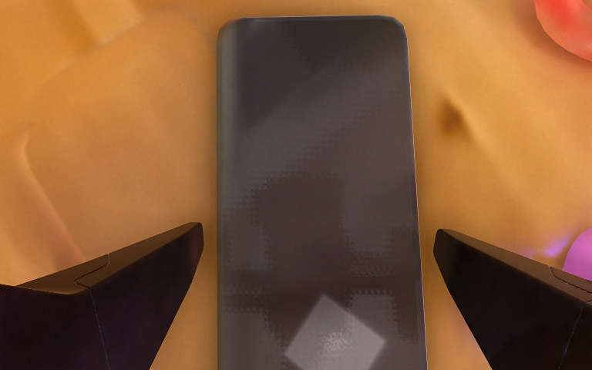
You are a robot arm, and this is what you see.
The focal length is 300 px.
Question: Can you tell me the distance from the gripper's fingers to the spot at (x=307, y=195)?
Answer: 0.7 inches.

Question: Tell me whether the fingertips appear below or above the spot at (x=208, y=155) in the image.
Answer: Below.

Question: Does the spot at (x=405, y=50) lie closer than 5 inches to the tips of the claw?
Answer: Yep.

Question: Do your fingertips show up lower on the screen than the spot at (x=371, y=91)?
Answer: Yep.

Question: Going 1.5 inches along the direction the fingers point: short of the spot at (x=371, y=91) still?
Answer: Nope.

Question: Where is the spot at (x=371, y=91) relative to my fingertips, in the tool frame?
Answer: 0.8 inches to the right; 2.0 inches up; 0.8 inches forward.

